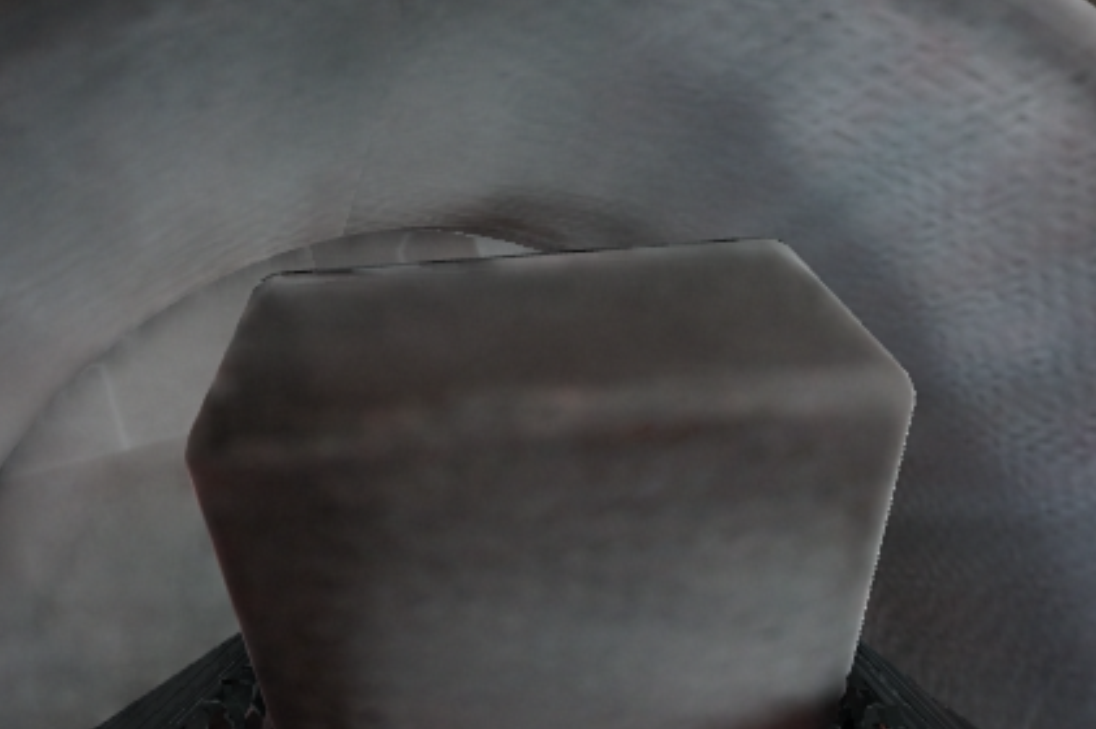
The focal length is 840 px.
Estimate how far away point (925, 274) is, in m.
0.204
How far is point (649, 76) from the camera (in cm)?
16.7
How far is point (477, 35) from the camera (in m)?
0.146
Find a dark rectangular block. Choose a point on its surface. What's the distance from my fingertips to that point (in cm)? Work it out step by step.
Where the fingertips would meet: at (557, 644), depth ~ 10.1 cm
Dark rectangular block: at (623, 673), depth ~ 7.5 cm
Forward = object depth - fingertip depth = 7.5 - 10.1 = -2.6 cm
Right of the fingertips ~ 0.6 cm
Down from the fingertips ~ -0.5 cm
Total distance = sqrt(forward**2 + right**2 + down**2) = sqrt((-2.6)**2 + 0.6**2 + (-0.5)**2) = 2.7 cm
